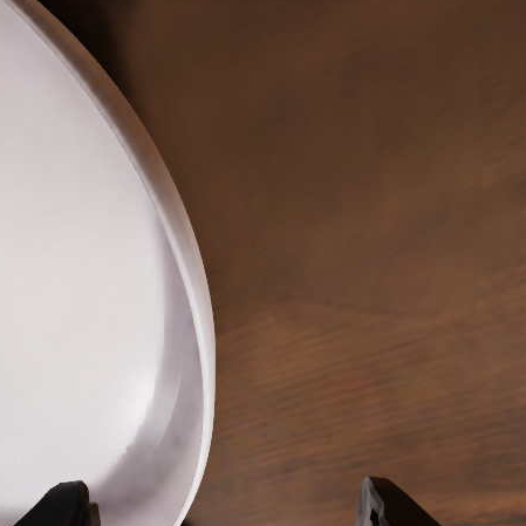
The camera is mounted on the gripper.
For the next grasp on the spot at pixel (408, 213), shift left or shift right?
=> Right
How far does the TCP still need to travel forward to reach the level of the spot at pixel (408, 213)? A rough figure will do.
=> Approx. 4 in
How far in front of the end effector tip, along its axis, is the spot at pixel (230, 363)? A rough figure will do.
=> Approx. 4 in
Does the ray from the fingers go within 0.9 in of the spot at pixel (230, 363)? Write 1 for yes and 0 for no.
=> 0
